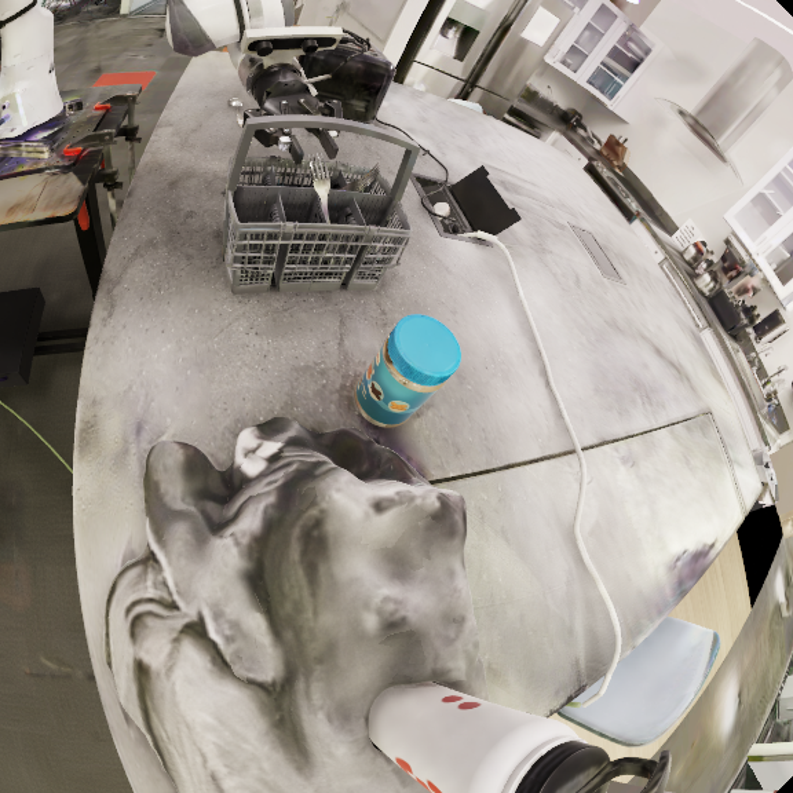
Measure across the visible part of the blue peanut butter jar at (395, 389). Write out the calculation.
True size ~ 6.8 cm
Endpoints: (367, 367), (417, 408)
Size in pixels = sqrt((417 - 367)**2 + (408 - 367)**2) = 65 px
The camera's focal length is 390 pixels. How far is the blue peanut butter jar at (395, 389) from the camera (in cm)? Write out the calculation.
Distance = focal length * true size / size in pixels = 390 * 6.8 / 65 = 40.8 cm
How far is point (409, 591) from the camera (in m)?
0.301
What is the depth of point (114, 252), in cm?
41.8
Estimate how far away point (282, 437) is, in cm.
37.5
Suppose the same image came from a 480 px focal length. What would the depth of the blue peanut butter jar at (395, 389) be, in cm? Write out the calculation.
Distance = focal length * true size / size in pixels = 480 * 6.8 / 65 = 50.2 cm
